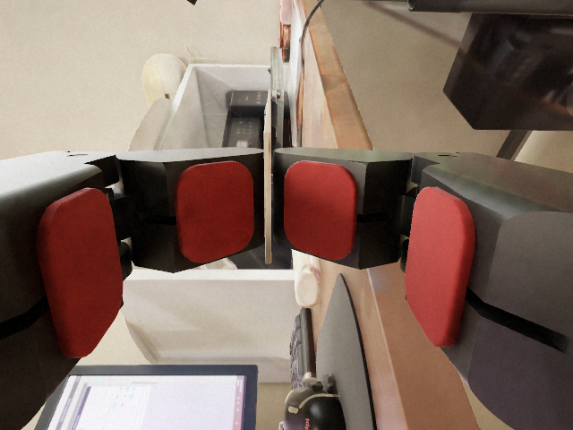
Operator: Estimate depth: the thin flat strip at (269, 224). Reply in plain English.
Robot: The distance between the lens and the thin flat strip at (269, 224) is 12.4 cm.
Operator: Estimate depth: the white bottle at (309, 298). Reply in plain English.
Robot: The distance between the lens and the white bottle at (309, 298) is 34.3 cm.
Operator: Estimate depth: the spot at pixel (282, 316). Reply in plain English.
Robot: The distance between the lens and the spot at pixel (282, 316) is 49.2 cm.
